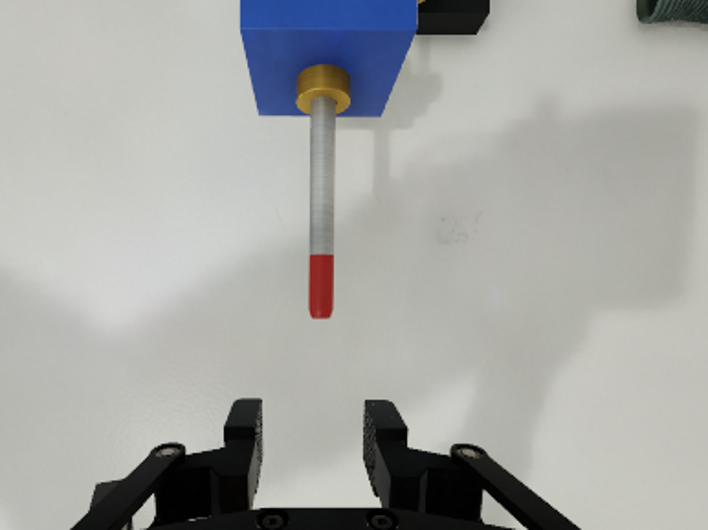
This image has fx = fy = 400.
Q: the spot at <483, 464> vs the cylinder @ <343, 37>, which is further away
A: cylinder @ <343, 37>
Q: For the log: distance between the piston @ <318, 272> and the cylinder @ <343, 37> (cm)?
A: 6.3
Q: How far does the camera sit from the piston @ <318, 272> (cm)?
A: 12.3
